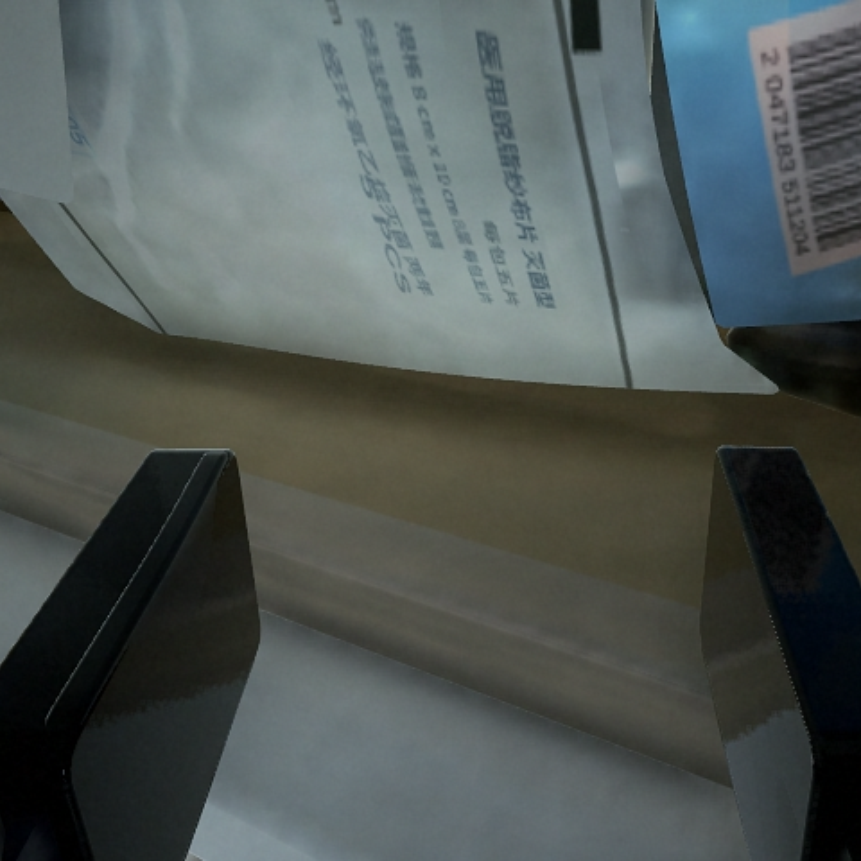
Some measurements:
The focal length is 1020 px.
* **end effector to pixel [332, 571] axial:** 4 centimetres
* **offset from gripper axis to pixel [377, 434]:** left: 2 centimetres, down: 3 centimetres
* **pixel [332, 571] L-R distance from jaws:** left: 2 centimetres
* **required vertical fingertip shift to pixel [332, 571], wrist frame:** down: 3 centimetres
